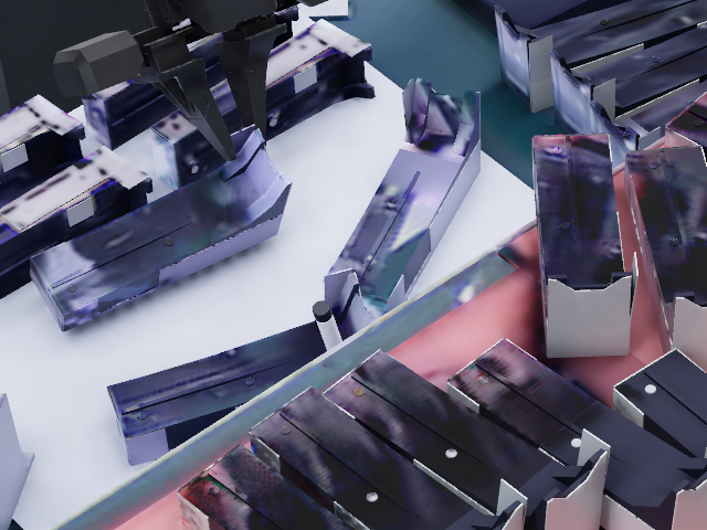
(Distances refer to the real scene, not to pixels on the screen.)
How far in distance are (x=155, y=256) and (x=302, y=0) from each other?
184mm

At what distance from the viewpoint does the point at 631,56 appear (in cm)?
158.3

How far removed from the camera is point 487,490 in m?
1.173

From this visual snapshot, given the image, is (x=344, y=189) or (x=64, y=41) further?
(x=64, y=41)

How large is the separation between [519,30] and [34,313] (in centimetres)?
38.4

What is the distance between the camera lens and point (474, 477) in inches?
46.48

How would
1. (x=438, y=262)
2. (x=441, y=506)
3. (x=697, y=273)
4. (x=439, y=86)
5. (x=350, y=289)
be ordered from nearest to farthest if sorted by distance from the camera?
(x=441, y=506)
(x=697, y=273)
(x=350, y=289)
(x=438, y=262)
(x=439, y=86)

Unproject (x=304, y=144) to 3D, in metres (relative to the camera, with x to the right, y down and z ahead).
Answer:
(-0.033, -0.082, 1.577)

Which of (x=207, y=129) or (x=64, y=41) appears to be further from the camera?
(x=64, y=41)

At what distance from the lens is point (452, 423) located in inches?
47.68

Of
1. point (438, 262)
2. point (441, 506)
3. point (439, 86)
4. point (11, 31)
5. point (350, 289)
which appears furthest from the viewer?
point (11, 31)

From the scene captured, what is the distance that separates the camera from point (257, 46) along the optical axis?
1.445 metres

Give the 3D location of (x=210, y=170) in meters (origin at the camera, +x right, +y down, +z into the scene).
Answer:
(-0.095, -0.063, 1.556)

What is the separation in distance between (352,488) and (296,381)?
11.3cm

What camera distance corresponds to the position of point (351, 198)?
153.7 centimetres

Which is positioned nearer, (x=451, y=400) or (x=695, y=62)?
(x=451, y=400)

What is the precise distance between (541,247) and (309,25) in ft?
1.386

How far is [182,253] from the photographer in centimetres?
145.7

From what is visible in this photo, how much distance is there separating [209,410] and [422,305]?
0.151 meters

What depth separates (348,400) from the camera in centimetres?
122.9

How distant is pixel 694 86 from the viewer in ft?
5.122

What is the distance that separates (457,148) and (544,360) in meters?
0.272

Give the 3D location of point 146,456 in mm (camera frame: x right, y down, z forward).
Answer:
(-123, 113, 1381)
